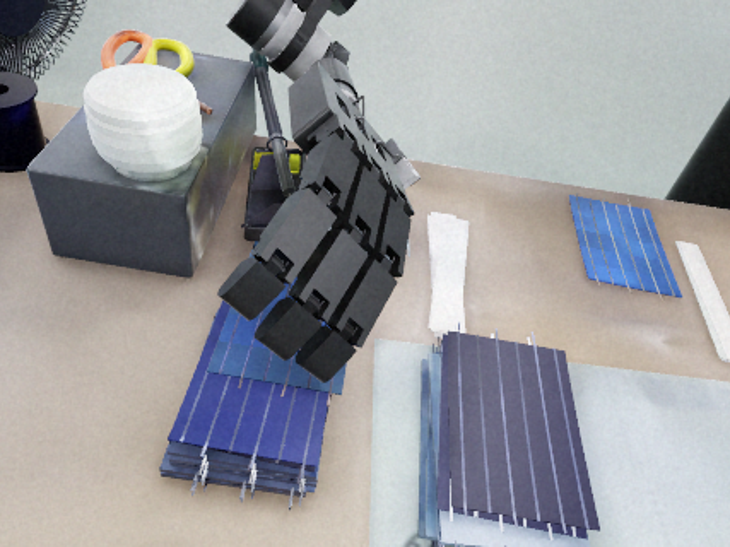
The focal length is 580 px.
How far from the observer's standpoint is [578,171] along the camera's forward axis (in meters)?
2.26

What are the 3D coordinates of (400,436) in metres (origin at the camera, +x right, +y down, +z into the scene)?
(0.029, 0.131, 0.468)

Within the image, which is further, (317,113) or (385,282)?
(317,113)

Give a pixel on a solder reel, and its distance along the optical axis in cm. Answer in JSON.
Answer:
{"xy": [0, 108], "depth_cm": 57.6}

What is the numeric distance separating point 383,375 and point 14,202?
0.42 m

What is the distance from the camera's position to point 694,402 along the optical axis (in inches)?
21.31

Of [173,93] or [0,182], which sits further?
[0,182]

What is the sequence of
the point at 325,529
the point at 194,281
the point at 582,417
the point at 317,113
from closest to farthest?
the point at 325,529 < the point at 317,113 < the point at 582,417 < the point at 194,281

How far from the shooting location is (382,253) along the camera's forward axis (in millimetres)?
407

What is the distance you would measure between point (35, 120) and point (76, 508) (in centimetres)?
43.0

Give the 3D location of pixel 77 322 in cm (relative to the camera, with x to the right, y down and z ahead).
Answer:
(-25.1, 4.3, 50.1)

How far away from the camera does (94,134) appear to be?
45.3 cm

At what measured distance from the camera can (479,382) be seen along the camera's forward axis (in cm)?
47.6

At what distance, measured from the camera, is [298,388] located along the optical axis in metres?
0.45

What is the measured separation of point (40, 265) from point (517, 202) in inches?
21.16

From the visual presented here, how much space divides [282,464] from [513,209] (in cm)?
45.0

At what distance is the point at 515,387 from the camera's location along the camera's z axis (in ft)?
1.57

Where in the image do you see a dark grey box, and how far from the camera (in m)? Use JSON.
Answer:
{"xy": [135, 219], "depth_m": 0.506}

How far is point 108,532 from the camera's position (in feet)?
1.26

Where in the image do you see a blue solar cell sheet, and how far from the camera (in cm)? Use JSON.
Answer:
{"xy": [614, 260], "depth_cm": 67.3}
